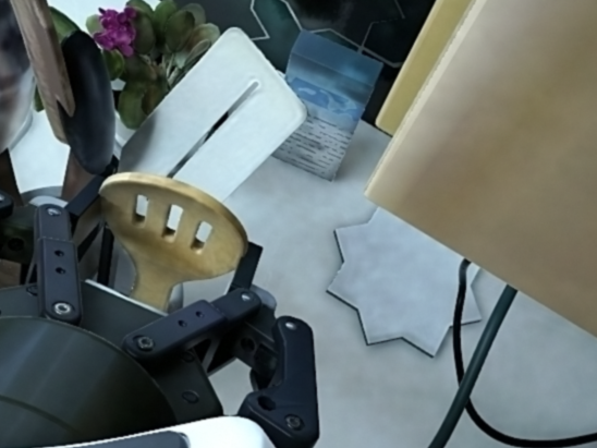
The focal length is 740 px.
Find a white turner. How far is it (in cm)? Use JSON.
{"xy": [157, 157], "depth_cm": 43.3}
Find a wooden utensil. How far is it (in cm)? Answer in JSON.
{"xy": [44, 47], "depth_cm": 35.6}
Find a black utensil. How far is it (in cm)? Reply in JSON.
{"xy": [92, 103], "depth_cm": 40.1}
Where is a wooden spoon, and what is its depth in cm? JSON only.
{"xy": [155, 261], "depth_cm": 33.4}
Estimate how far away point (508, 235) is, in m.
0.177
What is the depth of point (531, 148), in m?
0.148
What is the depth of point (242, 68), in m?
0.406
